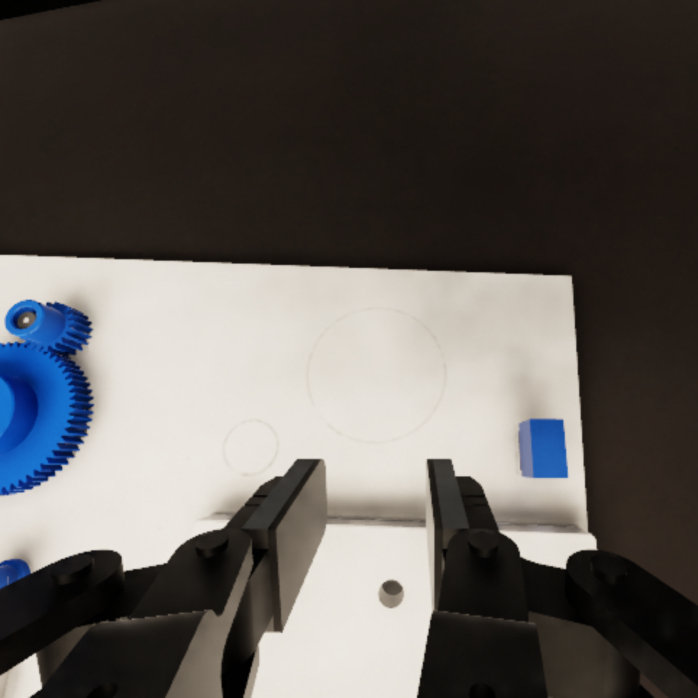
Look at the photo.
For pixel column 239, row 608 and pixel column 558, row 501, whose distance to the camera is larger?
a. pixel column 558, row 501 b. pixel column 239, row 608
a. pixel column 558, row 501
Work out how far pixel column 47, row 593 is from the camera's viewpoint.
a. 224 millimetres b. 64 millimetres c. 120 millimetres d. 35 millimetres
b. 64 millimetres
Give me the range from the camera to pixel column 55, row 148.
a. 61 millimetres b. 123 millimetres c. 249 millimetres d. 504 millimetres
c. 249 millimetres
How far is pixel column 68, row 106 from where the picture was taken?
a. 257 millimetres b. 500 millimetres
a. 257 millimetres
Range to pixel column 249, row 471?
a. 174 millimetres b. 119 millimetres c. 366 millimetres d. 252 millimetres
a. 174 millimetres
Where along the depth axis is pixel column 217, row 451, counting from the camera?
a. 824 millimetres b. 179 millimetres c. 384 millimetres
b. 179 millimetres
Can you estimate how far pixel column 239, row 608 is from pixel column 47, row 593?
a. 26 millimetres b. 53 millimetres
a. 26 millimetres
